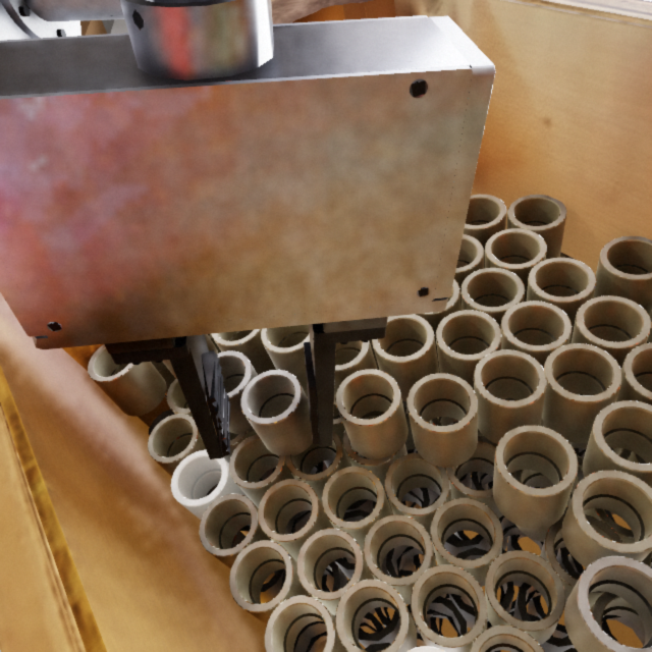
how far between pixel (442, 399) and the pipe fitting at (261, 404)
About 96 mm

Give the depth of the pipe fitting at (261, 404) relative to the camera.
About 284 mm

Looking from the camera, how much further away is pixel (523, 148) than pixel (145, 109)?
About 179 mm

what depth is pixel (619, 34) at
About 222 mm

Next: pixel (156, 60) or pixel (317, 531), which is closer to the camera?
Pixel (156, 60)

